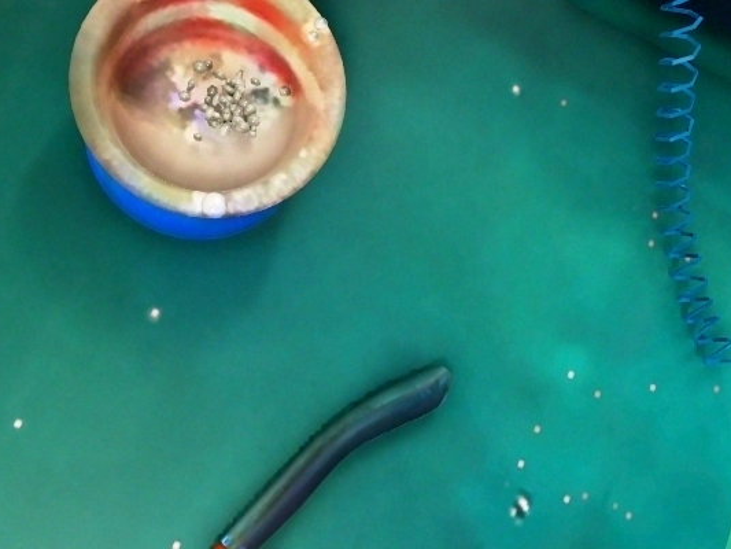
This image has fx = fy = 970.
Input: Can you tell how far the blue container at 259,87 is from the camera (inches)?
Output: 13.3 inches
Input: Tell me if the blue coiled cord at 675,62 is nearer to the camera than 20 inches.
Output: yes
Input: Depth to pixel 613,234, please. Answer in inches.
Output: 15.1 inches
Input: What is the distance between the blue coiled cord at 675,62 and the blue container at 259,87, measured point to point (inches)?
Output: 5.7 inches
Input: Please report the distance between the lens and pixel 432,62. Answer in inches.
Output: 14.9 inches
